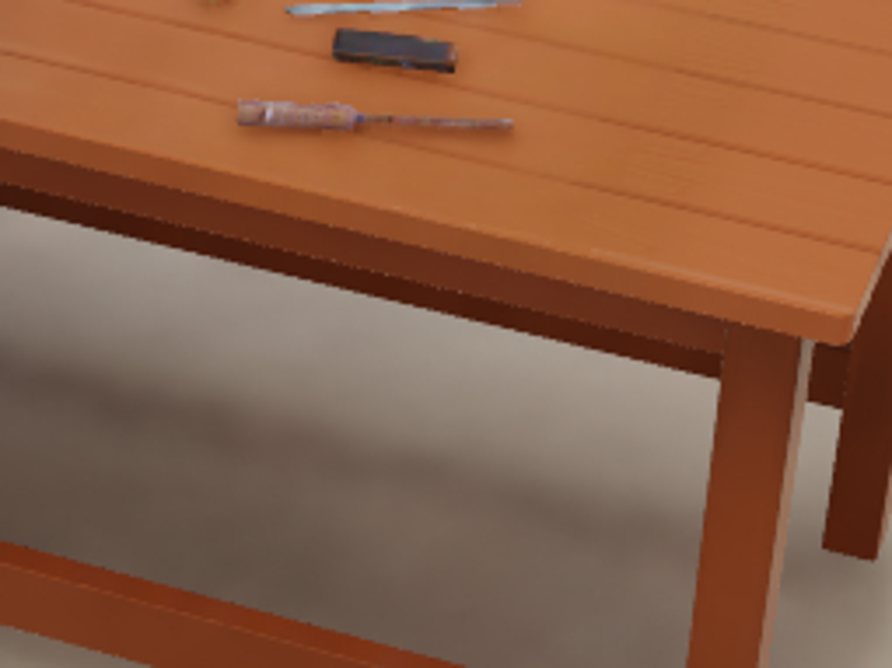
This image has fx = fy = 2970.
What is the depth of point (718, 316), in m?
1.284
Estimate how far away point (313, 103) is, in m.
1.382
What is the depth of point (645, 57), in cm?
143.3
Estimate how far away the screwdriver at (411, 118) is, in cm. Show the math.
Actual size ~ 12.6 cm
Edge pixels: (238, 112), (513, 123)
Size in the image = sqrt((513 - 238)**2 + (123 - 112)**2) = 275 px
Depth = focal length * actual size / size in the image = 2970 * 12.6 / 275 = 136.1 cm
